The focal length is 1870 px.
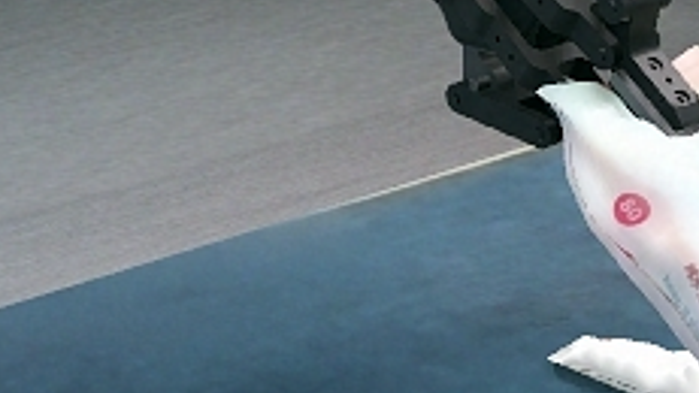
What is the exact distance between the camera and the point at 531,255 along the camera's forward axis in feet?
3.251

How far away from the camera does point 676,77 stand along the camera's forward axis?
0.657 m

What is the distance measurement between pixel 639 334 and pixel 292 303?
180mm

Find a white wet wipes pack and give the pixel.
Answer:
(688, 237)

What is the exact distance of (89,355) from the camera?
91.5 cm

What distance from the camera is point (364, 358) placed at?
0.891m

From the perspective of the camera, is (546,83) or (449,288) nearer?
(546,83)

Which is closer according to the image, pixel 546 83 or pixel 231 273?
pixel 546 83

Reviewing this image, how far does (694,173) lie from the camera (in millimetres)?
638

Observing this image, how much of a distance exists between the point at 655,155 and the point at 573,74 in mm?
75

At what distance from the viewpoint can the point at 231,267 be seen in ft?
3.291

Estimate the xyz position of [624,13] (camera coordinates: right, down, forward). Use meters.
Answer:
(0.095, -0.063, 0.647)

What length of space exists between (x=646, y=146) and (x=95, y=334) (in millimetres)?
384

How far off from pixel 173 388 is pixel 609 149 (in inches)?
12.23

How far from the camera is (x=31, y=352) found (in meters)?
0.922

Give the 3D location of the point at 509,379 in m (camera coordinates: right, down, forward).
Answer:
(0.074, 0.085, 0.860)

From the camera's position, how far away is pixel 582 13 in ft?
2.177
